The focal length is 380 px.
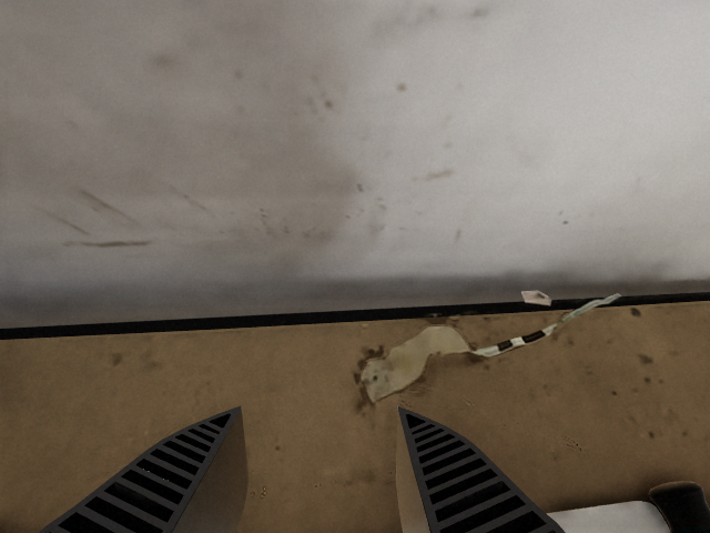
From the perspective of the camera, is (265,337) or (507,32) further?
(265,337)

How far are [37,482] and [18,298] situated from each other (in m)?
0.106

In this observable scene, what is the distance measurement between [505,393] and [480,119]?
0.117 meters

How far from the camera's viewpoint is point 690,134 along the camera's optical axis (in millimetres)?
122

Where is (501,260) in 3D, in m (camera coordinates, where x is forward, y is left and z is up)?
(0.189, -0.074, 0.003)

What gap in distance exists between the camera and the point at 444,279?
206 mm

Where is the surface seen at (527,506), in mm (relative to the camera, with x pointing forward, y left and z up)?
(68, -31, -43)

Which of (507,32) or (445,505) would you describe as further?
(507,32)

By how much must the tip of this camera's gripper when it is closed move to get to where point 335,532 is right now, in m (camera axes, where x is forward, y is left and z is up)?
(0.040, -0.002, -0.051)

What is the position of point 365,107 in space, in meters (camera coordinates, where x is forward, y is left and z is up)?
(0.107, -0.003, 0.045)

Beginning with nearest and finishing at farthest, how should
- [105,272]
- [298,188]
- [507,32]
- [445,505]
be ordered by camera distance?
[445,505] → [507,32] → [298,188] → [105,272]

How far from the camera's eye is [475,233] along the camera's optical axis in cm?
16.7

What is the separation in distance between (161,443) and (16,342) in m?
0.141

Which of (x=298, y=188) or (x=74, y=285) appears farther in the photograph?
(x=74, y=285)

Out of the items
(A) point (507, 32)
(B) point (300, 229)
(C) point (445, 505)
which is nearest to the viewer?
(C) point (445, 505)

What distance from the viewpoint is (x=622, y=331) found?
0.182m

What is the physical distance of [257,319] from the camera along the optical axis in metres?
0.180

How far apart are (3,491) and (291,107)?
0.178 m

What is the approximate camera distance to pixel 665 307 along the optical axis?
0.189m

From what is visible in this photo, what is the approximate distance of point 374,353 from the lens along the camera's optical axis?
173mm

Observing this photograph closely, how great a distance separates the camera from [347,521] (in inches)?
5.62

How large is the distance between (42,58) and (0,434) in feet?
0.492

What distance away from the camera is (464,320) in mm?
182

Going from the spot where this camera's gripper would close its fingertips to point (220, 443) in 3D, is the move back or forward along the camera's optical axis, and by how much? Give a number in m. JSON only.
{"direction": "back", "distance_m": 0.018}

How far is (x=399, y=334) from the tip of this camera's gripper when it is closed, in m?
0.084

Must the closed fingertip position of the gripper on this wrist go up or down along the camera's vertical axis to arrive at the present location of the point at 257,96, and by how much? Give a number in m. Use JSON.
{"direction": "up", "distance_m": 0.094}

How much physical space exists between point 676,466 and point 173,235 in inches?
9.00
